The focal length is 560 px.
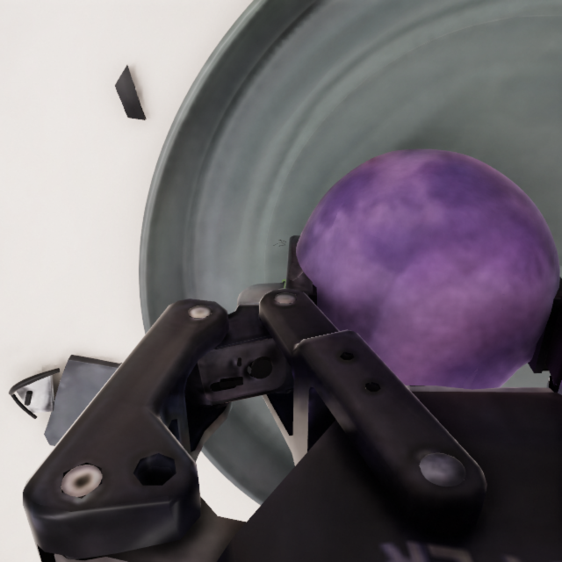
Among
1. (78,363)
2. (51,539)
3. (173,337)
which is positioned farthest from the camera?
(78,363)

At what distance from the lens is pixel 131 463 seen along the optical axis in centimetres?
8.1

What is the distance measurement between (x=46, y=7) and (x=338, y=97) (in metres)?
0.095

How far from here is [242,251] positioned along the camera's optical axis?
20.3 cm

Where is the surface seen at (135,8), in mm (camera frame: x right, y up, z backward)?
(-45, 85, -175)

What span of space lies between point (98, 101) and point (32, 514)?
0.484ft

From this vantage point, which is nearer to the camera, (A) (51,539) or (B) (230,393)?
(A) (51,539)

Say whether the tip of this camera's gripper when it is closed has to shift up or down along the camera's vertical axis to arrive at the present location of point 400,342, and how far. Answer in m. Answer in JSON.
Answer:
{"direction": "down", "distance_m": 0.020}

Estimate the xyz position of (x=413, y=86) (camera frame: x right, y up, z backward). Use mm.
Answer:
(42, 61, -177)

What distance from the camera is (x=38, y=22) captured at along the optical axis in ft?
0.580

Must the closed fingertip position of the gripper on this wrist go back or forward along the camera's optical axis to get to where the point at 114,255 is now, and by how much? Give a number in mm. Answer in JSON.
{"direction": "forward", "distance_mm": 42}

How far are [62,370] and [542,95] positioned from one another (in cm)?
20.9

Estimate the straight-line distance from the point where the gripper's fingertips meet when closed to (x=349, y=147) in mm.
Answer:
42

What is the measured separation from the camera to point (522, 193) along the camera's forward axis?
13.1 cm

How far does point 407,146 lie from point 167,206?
3.18 inches

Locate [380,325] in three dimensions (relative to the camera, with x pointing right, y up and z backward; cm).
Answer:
(2.2, -1.0, -12.4)

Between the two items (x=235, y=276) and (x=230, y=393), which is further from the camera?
(x=235, y=276)

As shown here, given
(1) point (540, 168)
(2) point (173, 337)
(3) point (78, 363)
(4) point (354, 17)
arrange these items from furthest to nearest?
(3) point (78, 363) → (1) point (540, 168) → (4) point (354, 17) → (2) point (173, 337)

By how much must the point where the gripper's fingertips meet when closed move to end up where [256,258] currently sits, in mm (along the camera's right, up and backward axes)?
(-45, 1, -32)

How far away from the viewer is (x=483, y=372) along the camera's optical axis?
0.424 feet

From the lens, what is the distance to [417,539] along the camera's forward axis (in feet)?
0.238

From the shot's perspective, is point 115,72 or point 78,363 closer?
point 115,72

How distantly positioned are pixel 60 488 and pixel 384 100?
14.8 centimetres

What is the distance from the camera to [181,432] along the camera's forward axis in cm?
10.5

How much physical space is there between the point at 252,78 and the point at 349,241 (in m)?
0.075

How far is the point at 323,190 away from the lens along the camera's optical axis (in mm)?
193

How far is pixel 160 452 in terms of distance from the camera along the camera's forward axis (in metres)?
0.083
